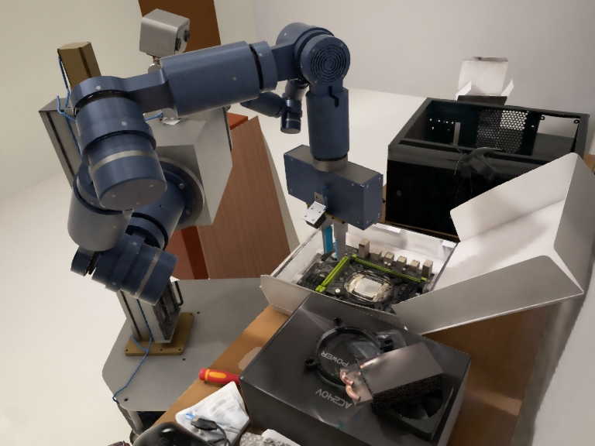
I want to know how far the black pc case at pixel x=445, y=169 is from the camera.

844 mm

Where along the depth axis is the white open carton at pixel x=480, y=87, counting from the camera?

1198 mm

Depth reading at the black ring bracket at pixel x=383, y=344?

577 mm

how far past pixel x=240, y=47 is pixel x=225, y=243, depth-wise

1454 mm

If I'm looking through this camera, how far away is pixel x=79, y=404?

1766 mm

